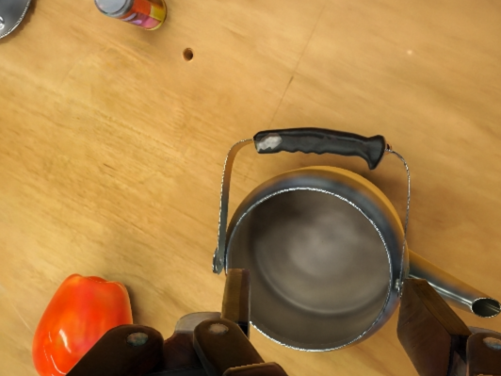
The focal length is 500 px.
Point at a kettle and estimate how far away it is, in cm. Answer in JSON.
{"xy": [299, 269], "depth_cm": 36.1}
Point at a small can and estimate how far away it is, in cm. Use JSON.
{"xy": [127, 9], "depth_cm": 32.5}
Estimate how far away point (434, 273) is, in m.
0.282
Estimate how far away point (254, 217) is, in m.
0.365
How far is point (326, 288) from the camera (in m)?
0.357
